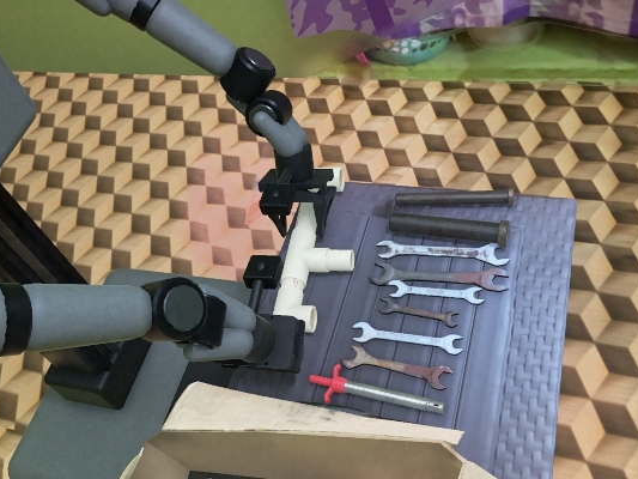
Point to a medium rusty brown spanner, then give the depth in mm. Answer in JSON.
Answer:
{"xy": [364, 359], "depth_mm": 896}

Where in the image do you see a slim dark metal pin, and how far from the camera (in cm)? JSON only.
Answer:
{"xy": [466, 195], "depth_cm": 100.7}

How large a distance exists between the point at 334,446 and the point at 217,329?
18.5cm

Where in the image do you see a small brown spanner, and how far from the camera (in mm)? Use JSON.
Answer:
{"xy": [398, 308], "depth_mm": 933}

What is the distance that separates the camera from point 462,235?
3.159ft

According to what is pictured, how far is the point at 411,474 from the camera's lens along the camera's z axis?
0.654 meters

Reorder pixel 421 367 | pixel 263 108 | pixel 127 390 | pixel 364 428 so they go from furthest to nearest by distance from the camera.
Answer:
pixel 127 390 > pixel 263 108 > pixel 421 367 > pixel 364 428

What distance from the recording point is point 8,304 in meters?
0.559

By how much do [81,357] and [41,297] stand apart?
1.866 ft

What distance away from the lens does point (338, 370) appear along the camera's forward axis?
0.891m

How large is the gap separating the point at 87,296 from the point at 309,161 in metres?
0.445

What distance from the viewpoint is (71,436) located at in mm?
1195

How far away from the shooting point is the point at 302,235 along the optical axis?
100.9 cm

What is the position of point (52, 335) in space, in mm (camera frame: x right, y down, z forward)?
(-234, 84, 584)

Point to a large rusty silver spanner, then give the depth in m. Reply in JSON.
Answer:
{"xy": [451, 252], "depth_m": 0.971}

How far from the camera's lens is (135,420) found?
118.6cm

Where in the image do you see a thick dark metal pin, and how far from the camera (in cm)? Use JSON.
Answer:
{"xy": [403, 222], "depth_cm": 99.3}

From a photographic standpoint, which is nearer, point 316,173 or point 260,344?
point 260,344

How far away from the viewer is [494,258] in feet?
3.112

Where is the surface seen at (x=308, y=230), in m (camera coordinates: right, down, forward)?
(-0.016, -0.014, 1.016)

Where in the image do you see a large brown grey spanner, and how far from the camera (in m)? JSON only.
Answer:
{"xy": [482, 277], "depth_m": 0.933}

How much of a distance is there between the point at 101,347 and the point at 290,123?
0.520 metres
